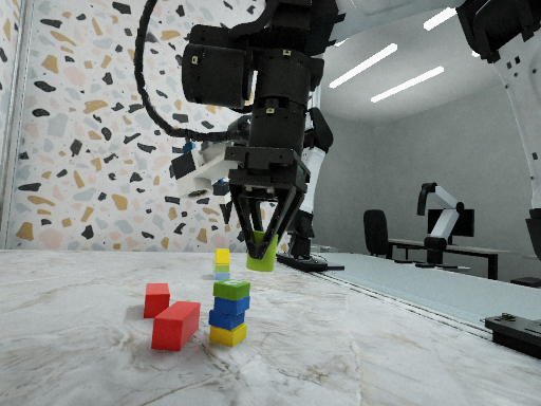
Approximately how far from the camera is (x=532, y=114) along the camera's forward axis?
0.292 m

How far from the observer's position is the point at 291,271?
72.5cm

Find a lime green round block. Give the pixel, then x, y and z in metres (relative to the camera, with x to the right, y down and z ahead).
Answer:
(264, 263), at (-0.006, 0.059, 0.269)

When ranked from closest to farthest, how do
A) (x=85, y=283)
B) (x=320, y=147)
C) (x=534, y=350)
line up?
(x=534, y=350), (x=85, y=283), (x=320, y=147)

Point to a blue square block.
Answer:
[244,306]

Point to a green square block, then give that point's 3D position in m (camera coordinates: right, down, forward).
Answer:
[225, 285], at (-0.045, 0.084, 0.283)

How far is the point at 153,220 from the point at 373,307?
0.768m

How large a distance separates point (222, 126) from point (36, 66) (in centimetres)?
58.1

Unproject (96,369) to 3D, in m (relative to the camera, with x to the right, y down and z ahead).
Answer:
(-0.138, 0.132, 0.222)

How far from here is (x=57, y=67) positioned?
0.852 meters

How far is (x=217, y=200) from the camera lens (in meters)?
0.636

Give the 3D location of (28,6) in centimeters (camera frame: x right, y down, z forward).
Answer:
(-69.0, -55.8, 79.4)

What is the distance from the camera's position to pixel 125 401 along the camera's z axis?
0.187 meters

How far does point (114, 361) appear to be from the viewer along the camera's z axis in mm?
236

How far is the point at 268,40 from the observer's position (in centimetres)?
28.0

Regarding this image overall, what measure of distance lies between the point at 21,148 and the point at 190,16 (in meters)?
0.733

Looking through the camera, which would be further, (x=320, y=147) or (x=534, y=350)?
(x=320, y=147)

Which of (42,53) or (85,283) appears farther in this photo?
(42,53)

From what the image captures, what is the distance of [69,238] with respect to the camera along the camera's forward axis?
855 mm

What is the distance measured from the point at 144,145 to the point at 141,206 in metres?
0.212

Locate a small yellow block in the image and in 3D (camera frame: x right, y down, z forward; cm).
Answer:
(213, 336), at (-5.7, 13.6, 28.3)

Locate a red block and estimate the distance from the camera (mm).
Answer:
(165, 331), 260 mm
